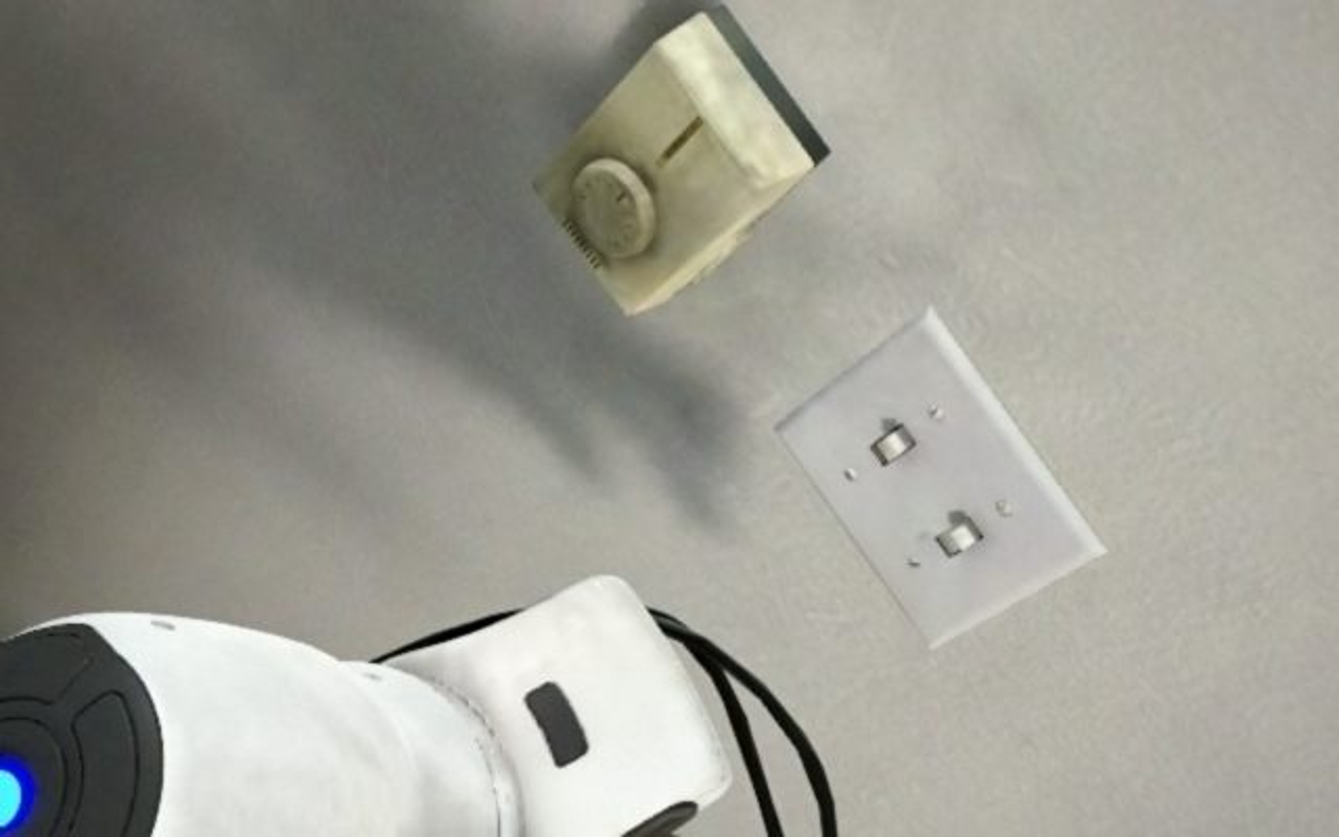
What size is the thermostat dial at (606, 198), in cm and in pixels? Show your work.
True size ≈ 3.9 cm
Edge pixels: (585, 167), (641, 250)
Size in the image = √((641 − 585)² + (250 − 167)²) = 100 px
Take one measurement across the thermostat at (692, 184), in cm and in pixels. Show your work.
True size ≈ 8.3 cm
Edge pixels: (619, 84), (738, 247)
Size in the image = √((738 − 619)² + (247 − 84)²) = 202 px
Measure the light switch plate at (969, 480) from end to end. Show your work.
True size ≈ 11.4 cm
Edge pixels: (851, 367), (1019, 600)
Size in the image = √((1019 − 851)² + (600 − 367)²) = 287 px
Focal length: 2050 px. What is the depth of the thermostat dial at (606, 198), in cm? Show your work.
Distance = focal length × true size ÷ size in the image = 2050 × 3.9 ÷ 100 = 80.0 cm
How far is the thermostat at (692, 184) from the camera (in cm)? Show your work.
Distance = focal length × true size ÷ size in the image = 2050 × 8.3 ÷ 202 = 84.2 cm
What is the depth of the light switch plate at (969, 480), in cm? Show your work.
Distance = focal length × true size ÷ size in the image = 2050 × 11.4 ÷ 287 = 81.4 cm
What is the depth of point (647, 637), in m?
0.52
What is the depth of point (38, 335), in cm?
130.5
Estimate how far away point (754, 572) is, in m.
0.93
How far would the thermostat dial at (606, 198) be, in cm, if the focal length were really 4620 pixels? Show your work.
Distance = focal length × true size ÷ size in the image = 4620 × 3.9 ÷ 100 = 180.2 cm
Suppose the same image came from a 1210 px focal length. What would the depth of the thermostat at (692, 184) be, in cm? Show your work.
Distance = focal length × true size ÷ size in the image = 1210 × 8.3 ÷ 202 = 49.7 cm
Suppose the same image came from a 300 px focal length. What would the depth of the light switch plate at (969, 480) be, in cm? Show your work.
Distance = focal length × true size ÷ size in the image = 300 × 11.4 ÷ 287 = 11.9 cm
